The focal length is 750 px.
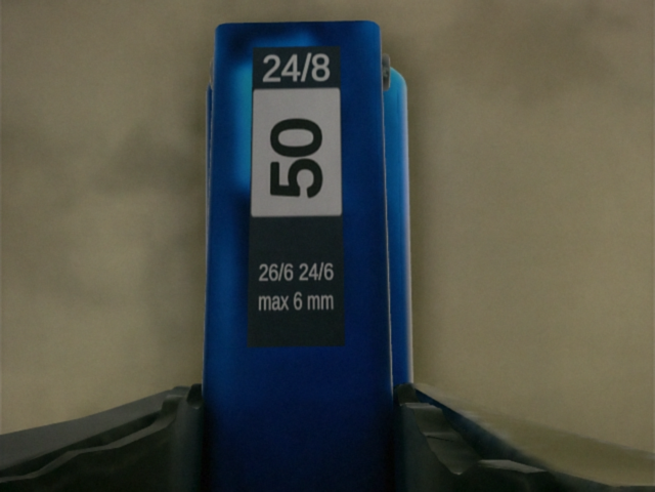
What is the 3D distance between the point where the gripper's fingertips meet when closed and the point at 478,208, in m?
0.053

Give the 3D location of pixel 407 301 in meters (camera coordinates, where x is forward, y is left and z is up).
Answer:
(0.127, -0.014, -0.009)

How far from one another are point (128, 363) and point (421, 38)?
82 millimetres

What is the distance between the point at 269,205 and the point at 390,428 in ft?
0.105

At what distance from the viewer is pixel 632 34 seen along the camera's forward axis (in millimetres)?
141

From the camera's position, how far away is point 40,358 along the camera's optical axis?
0.461 ft

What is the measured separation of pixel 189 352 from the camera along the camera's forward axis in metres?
0.140

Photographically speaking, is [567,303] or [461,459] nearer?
[461,459]

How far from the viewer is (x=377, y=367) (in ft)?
0.299

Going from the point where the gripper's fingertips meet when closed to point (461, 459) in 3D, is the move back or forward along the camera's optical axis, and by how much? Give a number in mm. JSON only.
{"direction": "back", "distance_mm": 44}

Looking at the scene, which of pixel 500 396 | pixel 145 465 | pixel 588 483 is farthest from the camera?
pixel 500 396

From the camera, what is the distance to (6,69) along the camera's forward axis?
142 mm

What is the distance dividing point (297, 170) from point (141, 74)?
58 mm

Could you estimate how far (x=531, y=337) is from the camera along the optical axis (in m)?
0.140

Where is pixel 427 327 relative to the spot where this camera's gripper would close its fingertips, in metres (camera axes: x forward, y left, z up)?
(0.035, -0.022, 0.002)

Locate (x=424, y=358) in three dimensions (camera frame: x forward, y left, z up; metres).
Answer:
(0.140, -0.018, -0.021)

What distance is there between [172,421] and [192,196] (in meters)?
0.077

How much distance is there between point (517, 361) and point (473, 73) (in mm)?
55

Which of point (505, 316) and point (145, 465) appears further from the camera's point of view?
point (505, 316)

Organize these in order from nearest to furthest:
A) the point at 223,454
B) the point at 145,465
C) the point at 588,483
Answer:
1. the point at 588,483
2. the point at 145,465
3. the point at 223,454

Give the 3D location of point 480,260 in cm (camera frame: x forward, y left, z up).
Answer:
(14.0, -2.9, -0.3)

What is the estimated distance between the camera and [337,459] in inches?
3.47

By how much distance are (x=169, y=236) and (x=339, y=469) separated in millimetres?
67

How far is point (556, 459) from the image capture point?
0.159ft

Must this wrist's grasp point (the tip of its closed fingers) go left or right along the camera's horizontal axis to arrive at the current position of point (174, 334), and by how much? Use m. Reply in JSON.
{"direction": "left", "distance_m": 0.025}

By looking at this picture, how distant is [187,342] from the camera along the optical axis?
5.52 inches

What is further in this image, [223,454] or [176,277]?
[176,277]
